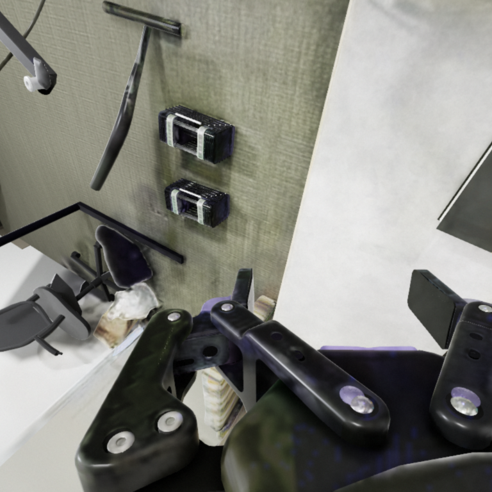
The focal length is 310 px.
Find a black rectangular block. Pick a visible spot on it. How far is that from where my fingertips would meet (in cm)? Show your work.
Where the fingertips would meet: pixel (327, 275), depth: about 17.0 cm
Black rectangular block: pixel (175, 197), depth: about 159.3 cm
Forward = object depth - fingertip depth = 159.3 - 17.0 = 142.3 cm
Right of the fingertips: about -51.0 cm
Down from the fingertips: about -26.7 cm
Total distance = sqrt(forward^2 + right^2 + down^2) = sqrt(142.3^2 + (-51.0)^2 + (-26.7)^2) = 153.5 cm
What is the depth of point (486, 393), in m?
0.070
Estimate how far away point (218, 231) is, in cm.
182.4
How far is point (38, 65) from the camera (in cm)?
36.5
